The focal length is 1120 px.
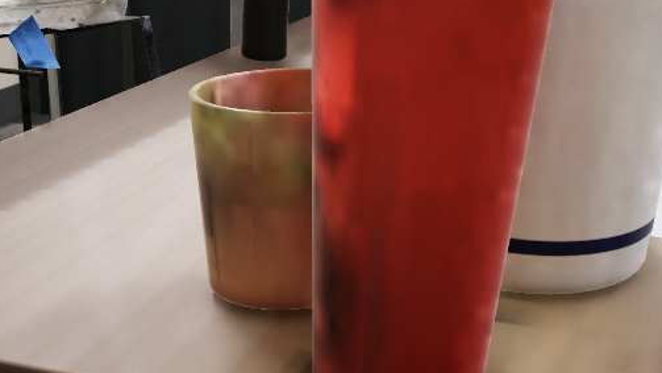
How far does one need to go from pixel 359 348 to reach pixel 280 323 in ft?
0.262

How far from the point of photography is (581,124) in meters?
0.418

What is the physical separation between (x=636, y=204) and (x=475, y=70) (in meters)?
0.156

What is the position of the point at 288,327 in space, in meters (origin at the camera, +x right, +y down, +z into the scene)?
(-0.016, 0.052, 0.413)

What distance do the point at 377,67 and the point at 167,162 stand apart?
1.019 feet

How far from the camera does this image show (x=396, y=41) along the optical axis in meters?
0.316

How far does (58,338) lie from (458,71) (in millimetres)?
181

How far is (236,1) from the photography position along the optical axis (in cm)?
186.7

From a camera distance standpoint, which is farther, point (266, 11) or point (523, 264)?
point (266, 11)

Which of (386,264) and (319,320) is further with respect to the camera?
(319,320)

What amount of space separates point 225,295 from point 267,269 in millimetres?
24

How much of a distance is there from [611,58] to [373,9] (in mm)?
129

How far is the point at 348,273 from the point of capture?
13.38 inches

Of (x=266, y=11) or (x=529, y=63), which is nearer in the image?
(x=529, y=63)

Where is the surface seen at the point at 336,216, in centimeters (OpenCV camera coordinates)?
(0.2, 0.9, 34.1)

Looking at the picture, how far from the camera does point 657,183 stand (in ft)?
1.488

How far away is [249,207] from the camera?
0.406 meters

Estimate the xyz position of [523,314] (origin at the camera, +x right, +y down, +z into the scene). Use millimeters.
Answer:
(74, 49, 428)

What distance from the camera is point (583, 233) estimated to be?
0.435m

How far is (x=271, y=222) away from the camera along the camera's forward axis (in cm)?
40.7

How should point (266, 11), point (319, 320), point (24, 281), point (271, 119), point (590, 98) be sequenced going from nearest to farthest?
point (319, 320)
point (271, 119)
point (590, 98)
point (24, 281)
point (266, 11)

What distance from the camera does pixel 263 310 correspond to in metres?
0.427

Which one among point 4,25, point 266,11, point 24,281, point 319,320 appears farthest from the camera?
point 4,25
